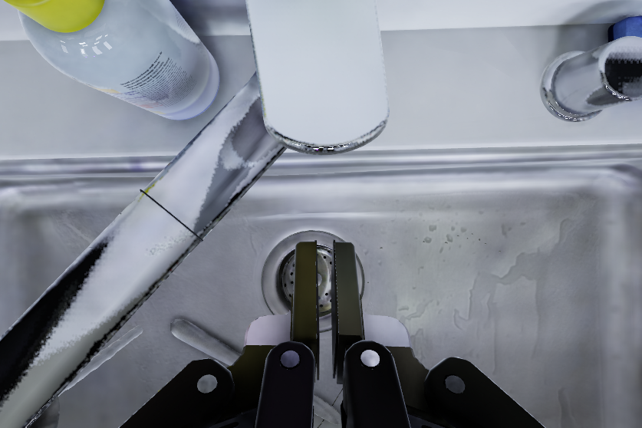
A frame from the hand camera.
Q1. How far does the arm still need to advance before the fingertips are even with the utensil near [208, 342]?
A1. I'd say 20.0 cm.

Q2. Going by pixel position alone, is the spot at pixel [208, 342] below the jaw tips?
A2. Yes.

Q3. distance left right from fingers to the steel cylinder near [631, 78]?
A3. Estimate: 20.6 cm right.

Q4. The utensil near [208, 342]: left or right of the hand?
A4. Pretty sure it's left.

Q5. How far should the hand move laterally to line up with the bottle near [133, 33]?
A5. Should be 8.2 cm left.

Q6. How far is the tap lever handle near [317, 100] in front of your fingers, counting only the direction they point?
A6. Estimated 1.9 cm.

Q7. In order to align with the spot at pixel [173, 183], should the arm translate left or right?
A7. Confirmed: left.

